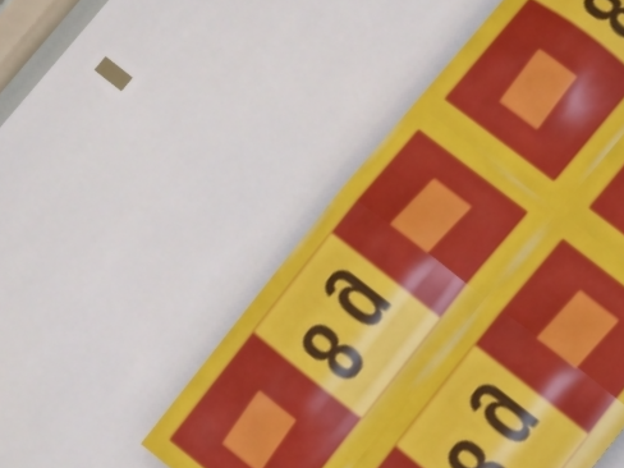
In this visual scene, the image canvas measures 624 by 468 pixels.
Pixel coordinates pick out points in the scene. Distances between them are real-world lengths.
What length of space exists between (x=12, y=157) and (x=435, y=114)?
9.6 centimetres

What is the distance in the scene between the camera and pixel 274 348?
75.8 cm

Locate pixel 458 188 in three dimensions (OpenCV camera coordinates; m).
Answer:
(0.031, -0.010, 0.759)

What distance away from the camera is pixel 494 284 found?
0.75 metres

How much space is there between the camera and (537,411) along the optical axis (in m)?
0.74

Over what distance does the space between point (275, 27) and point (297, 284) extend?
6.2 centimetres

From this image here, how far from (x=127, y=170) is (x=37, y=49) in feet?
0.12

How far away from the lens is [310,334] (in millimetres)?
755

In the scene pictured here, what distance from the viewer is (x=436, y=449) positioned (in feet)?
2.45

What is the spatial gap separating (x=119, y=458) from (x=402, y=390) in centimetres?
6.4

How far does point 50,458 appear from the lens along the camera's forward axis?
0.77m

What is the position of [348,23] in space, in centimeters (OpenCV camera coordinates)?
(0.8, -4.6, 78.6)

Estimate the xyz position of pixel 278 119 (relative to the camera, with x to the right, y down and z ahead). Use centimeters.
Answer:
(-0.7, -2.5, 78.3)

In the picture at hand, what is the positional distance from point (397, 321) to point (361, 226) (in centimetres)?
2.2

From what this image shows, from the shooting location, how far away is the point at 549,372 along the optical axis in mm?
742

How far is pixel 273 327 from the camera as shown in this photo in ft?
2.49

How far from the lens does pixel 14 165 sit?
78.7 centimetres

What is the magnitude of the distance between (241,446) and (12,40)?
0.335 ft
